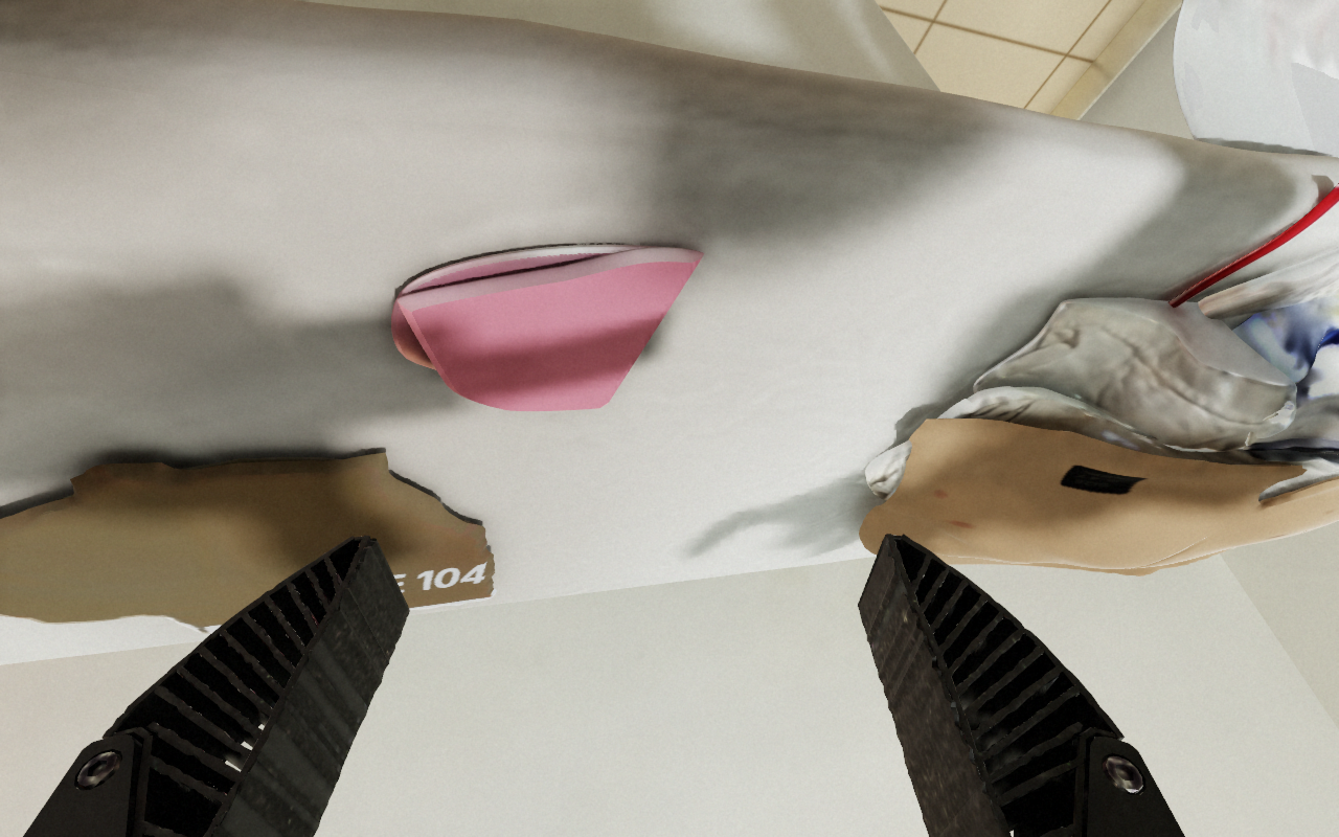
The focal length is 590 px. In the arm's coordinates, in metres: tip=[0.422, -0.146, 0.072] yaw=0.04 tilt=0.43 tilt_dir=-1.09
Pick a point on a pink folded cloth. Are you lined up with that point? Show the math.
Pink folded cloth: at (491, 326)
Where the gripper would land: (598, 286)
Offset right in the picture ≈ -0.036 m
Offset up in the picture ≈ -0.011 m
Picture right, in the arm's axes = (cos(yaw), sin(yaw)) = (cos(0.04), sin(0.04)) = (0.999, 0.040)
Picture up, in the arm's axes = (-sin(yaw), cos(yaw)) = (-0.040, 0.999)
Move = offset right * picture right + offset up * picture up = -0.036 * (0.999, 0.040) + (-0.011) * (-0.040, 0.999) = (-0.036, -0.012) m
Goal = tip + move = (0.422, -0.146) + (-0.036, -0.012) = (0.386, -0.158) m
Length of the move = sqrt((-0.036)^2 + (-0.012)^2) = 0.038 m
Lined up (within 0.02 m)? 0.038 >= 0.02, so no
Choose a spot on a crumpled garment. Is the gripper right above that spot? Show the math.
Crumpled garment: at (1193, 372)
Where the gripper would land: (598, 286)
Offset right in the picture ≈ 0.257 m
Offset up in the picture ≈ -0.077 m
Picture right, in the arm's axes = (cos(yaw), sin(yaw)) = (cos(0.04), sin(0.04)) = (0.999, 0.040)
Picture up, in the arm's axes = (-sin(yaw), cos(yaw)) = (-0.040, 0.999)
Move = offset right * picture right + offset up * picture up = 0.257 * (0.999, 0.040) + (-0.077) * (-0.040, 0.999) = (0.260, -0.067) m
Goal = tip + move = (0.422, -0.146) + (0.260, -0.067) = (0.682, -0.213) m
Length of the move = sqrt(0.260^2 + (-0.067)^2) = 0.268 m
Lined up (within 0.02 m)? 0.268 >= 0.02, so no
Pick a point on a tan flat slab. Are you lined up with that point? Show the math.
Tan flat slab: at (968, 509)
Where the gripper would land: (598, 286)
Offset right in the picture ≈ 0.218 m
Offset up in the picture ≈ -0.224 m
Picture right, in the arm's axes = (cos(yaw), sin(yaw)) = (cos(0.04), sin(0.04)) = (0.999, 0.040)
Picture up, in the arm's axes = (-sin(yaw), cos(yaw)) = (-0.040, 0.999)
Move = offset right * picture right + offset up * picture up = 0.218 * (0.999, 0.040) + (-0.224) * (-0.040, 0.999) = (0.227, -0.215) m
Goal = tip + move = (0.422, -0.146) + (0.227, -0.215) = (0.649, -0.361) m
Length of the move = sqrt(0.227^2 + (-0.215)^2) = 0.313 m
Lined up (within 0.02 m)? 0.313 >= 0.02, so no
